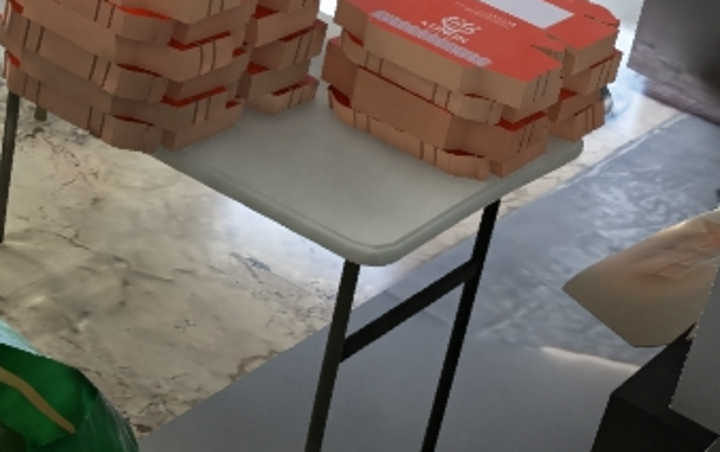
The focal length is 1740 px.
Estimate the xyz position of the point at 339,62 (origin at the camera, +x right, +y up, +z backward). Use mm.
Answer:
(-30, 250, -2700)

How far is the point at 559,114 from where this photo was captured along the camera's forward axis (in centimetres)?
273.2

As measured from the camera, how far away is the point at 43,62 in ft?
8.180

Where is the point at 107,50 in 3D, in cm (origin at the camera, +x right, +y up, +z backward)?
(-34.3, 23.8, -240.5)

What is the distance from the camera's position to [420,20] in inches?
104.38

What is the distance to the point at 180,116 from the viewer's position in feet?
8.000

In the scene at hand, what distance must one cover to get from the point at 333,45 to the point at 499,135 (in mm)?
309

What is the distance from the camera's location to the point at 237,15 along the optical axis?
8.113 feet

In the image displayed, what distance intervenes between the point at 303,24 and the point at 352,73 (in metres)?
0.113

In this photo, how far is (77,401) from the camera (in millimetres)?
2604

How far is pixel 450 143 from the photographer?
2603 millimetres

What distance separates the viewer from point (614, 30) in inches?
109.18

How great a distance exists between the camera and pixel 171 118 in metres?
2.438

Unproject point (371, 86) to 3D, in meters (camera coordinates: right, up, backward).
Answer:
(0.018, 0.210, -2.640)
